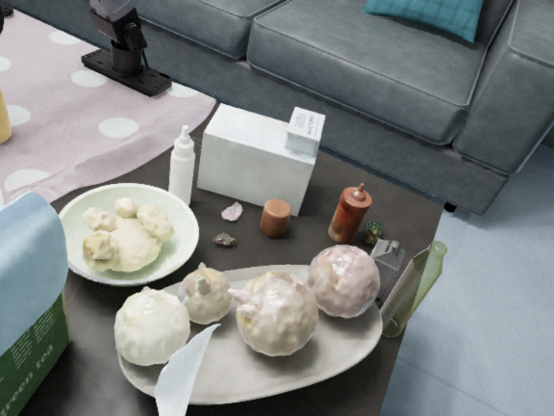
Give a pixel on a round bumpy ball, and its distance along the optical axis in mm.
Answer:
(286, 299), 484 mm

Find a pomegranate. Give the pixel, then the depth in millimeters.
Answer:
(342, 268), 541 millimeters

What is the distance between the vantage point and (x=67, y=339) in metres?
0.54

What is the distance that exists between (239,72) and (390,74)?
0.54 metres

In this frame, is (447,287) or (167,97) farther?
(447,287)

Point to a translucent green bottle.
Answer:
[417, 276]

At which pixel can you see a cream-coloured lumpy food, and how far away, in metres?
[112, 247], 0.593 metres

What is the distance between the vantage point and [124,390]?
20.79 inches

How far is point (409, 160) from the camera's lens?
152.8 cm

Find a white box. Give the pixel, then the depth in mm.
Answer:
(244, 145), 730 mm

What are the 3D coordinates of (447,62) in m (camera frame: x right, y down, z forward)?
(0.561, -0.478, 1.502)

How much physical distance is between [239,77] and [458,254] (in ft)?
3.15

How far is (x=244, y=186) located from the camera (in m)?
0.78

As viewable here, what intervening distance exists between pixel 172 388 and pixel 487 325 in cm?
110.6

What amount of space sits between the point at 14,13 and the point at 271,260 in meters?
0.94

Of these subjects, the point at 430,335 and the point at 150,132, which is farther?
the point at 430,335

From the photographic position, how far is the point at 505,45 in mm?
1296

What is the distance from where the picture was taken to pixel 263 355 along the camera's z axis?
0.53 metres

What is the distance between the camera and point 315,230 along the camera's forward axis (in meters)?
0.79

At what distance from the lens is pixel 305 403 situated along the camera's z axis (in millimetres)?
562

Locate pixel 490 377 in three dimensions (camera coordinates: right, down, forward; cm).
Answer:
(54.0, 42.8, 115.8)

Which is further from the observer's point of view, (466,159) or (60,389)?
(466,159)
